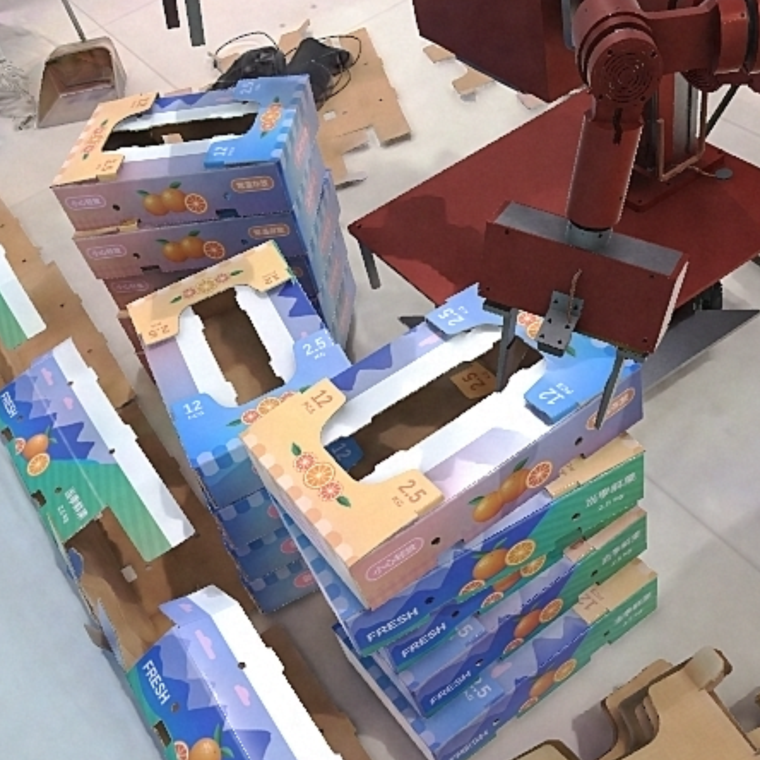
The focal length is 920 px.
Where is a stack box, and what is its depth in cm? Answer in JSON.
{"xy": [182, 189], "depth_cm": 148.8}
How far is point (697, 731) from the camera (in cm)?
106.4
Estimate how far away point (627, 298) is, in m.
0.75
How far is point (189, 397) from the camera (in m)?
1.27
